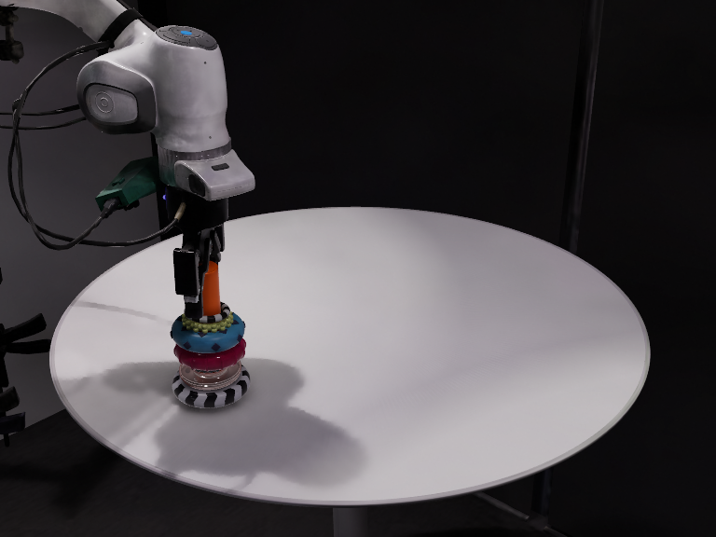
farthest of the yellow-green ring at pixel [194, 326] and the spot at pixel [342, 345]: the spot at pixel [342, 345]
measured depth of the ring stacking rack at pixel [236, 392]: 1.29 m
nearer of the spot at pixel [139, 254] and the spot at pixel [31, 304]: the spot at pixel [139, 254]
